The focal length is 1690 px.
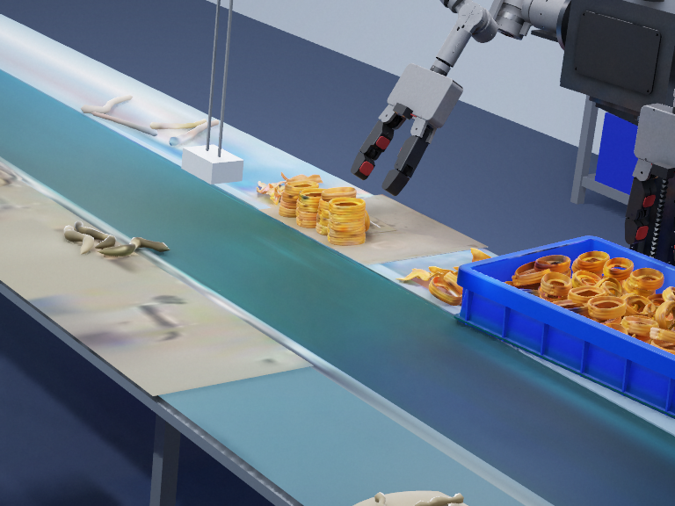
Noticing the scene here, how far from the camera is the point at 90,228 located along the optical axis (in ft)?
12.296

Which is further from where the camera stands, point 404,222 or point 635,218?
point 404,222

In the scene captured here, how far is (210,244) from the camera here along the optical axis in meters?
3.807

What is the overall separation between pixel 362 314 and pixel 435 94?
68.6 cm

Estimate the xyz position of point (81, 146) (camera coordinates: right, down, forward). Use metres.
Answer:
(-0.674, -0.281, 4.449)

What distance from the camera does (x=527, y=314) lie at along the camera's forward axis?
3335mm

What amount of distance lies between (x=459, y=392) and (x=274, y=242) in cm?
85.3

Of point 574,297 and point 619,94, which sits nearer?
point 574,297

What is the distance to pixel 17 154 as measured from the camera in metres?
4.323

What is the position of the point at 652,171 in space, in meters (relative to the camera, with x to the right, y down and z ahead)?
(0.643, -0.166, 3.451)

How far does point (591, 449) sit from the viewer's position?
297.4 centimetres

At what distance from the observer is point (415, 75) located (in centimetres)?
400.0

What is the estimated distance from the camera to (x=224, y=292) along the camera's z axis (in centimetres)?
353.1

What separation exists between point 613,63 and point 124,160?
4.228 ft

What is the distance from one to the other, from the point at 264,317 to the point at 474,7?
101.8cm

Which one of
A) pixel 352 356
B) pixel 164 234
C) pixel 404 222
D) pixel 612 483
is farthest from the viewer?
pixel 404 222

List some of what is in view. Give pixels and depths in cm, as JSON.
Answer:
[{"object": "flat grey-beige sheet", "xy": [424, 242], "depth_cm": 396.4}]

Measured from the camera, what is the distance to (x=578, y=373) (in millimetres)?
3271
